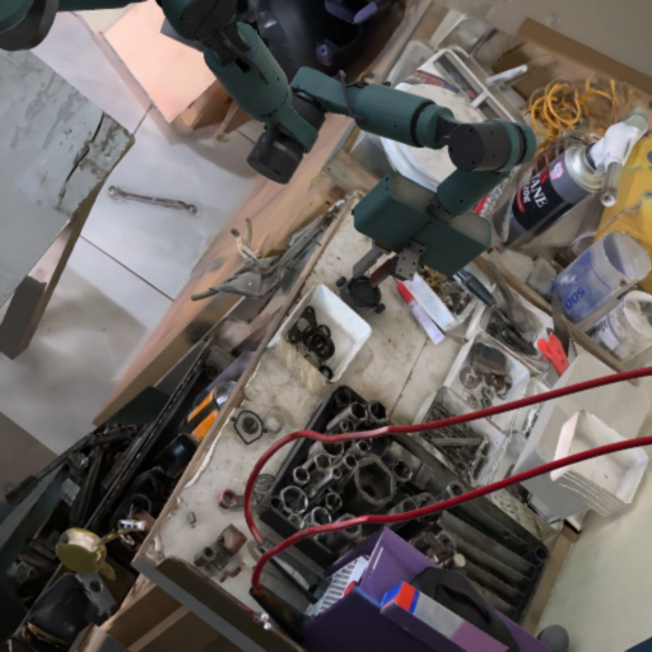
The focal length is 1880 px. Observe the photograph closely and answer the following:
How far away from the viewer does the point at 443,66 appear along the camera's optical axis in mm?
2562

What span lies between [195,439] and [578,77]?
2.668 feet

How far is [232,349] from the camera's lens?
2.738 m

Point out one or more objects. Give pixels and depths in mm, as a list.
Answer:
- dark round component (361, 310): 2357 mm

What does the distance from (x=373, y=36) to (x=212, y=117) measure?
1.553 ft

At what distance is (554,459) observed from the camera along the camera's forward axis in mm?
2265

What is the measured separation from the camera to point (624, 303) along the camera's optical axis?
2489 millimetres

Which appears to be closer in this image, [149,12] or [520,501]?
[520,501]

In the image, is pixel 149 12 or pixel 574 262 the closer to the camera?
pixel 574 262

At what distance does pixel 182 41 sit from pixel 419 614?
143.4 cm

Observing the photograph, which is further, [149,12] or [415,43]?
[149,12]

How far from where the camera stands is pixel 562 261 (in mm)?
2612

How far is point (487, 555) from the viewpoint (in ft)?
7.411

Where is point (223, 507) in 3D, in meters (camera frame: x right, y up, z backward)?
(-0.116, -0.205, -2.132)

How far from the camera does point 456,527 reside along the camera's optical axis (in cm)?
226.6

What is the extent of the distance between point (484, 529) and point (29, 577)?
0.692 metres

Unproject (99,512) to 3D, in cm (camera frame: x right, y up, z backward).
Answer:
(-30.3, -25.0, -252.5)

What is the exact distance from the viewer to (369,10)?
3.071 metres
